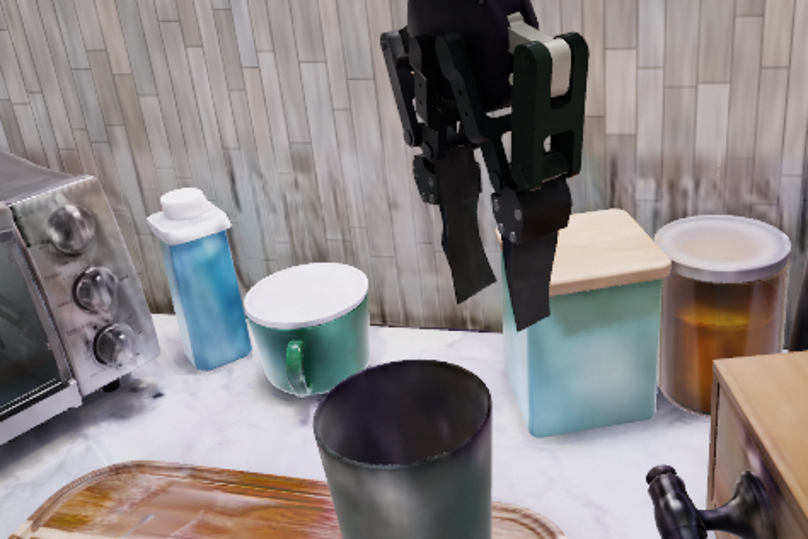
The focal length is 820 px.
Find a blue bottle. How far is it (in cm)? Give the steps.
Location: (207, 316)
Edge pixels: (171, 294), (236, 276)
Size in the image = sqrt((236 - 171)^2 + (294 - 276)^2) = 67 px
Actual size: about 6.4 cm
Depth = focal length * actual size / size in the image = 820 * 6.4 / 67 = 78.3 cm
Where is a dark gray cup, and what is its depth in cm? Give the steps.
Location: (409, 500)
Edge pixels: (320, 458), (492, 458)
Size in the image = 492 - 320 = 172 px
Actual size: about 8.5 cm
Depth = focal length * actual size / size in the image = 820 * 8.5 / 172 = 40.5 cm
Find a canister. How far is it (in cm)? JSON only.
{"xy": [578, 353], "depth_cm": 63.5}
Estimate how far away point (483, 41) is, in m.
0.326
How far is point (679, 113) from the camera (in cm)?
69.6
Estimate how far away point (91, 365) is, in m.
0.700
